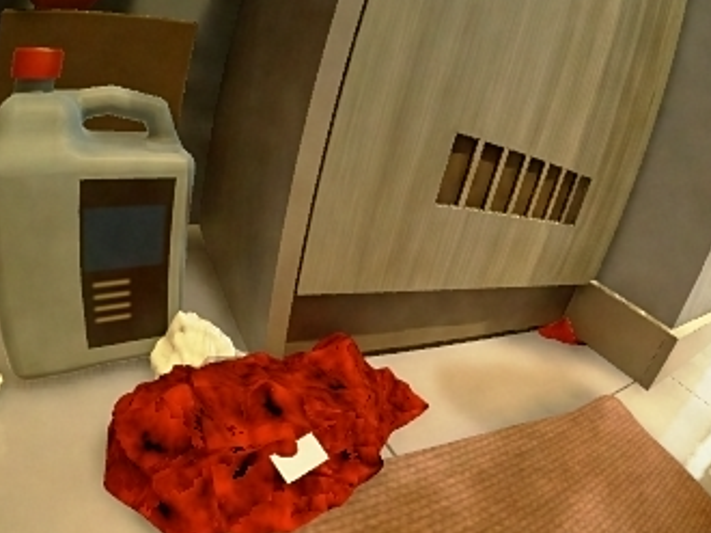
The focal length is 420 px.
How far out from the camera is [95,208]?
0.934 feet

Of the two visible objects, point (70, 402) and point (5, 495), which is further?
point (70, 402)

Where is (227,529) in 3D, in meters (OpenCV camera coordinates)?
(-0.092, 0.177, 0.238)

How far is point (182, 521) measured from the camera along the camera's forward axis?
22.6cm

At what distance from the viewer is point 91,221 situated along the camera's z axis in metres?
0.29

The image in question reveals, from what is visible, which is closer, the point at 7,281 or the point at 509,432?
the point at 7,281

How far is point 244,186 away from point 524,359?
17.62 inches

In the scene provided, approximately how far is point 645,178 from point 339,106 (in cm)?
55.7

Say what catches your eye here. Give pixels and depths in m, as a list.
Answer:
- red cloth (197, 480): 0.236 m
- jug (54, 236): 0.269 m
- wardrobe door (466, 188): 0.418 m

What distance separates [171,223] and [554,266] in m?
0.51

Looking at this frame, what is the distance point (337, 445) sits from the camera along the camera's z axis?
307mm

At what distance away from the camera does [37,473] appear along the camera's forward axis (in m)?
0.23

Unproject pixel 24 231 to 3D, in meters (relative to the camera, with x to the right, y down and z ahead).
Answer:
(-0.254, -0.029, 0.250)

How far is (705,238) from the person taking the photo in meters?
0.48

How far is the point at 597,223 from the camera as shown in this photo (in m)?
0.58

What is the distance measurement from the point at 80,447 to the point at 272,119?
337 mm

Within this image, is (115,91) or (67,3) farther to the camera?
(67,3)

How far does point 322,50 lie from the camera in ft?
0.96
